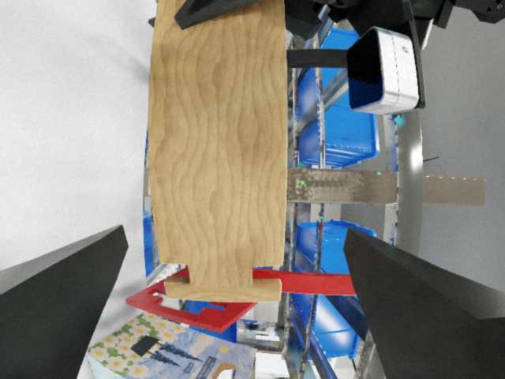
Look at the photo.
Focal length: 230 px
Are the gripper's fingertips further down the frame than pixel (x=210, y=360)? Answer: No.
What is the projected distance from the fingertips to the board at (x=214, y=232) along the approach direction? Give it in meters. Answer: 0.033
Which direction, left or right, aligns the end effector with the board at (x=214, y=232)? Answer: left
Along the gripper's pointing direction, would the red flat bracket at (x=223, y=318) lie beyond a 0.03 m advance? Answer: Yes.
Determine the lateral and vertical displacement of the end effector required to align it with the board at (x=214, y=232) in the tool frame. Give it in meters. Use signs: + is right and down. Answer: -0.012, 0.016
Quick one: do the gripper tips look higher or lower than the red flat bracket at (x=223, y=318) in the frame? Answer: Higher.
